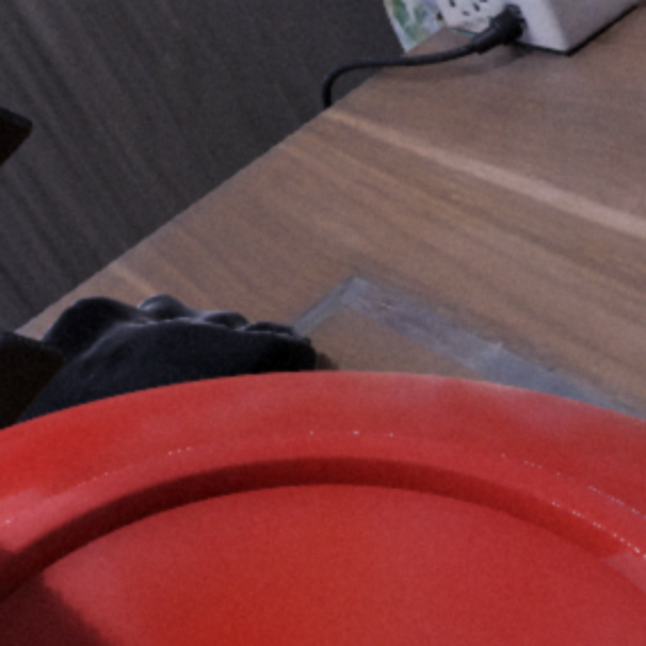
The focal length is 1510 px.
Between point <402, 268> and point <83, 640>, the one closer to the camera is point <83, 640>.
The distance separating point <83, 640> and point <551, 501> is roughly 3.5 centimetres.
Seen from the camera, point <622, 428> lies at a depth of 13.1 centimetres.
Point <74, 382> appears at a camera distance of 66.1 centimetres.
